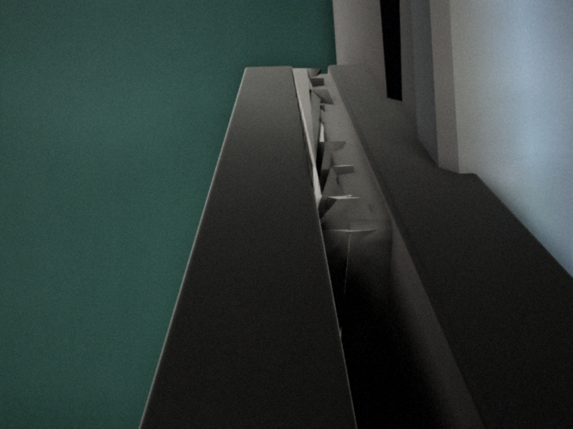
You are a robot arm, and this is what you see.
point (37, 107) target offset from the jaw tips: 5 cm left, 0 cm up and 3 cm forward
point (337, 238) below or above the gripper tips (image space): below
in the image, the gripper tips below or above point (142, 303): above
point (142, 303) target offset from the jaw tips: 3 cm left, 3 cm down and 1 cm forward
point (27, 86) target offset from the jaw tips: 5 cm left, 0 cm up and 3 cm forward
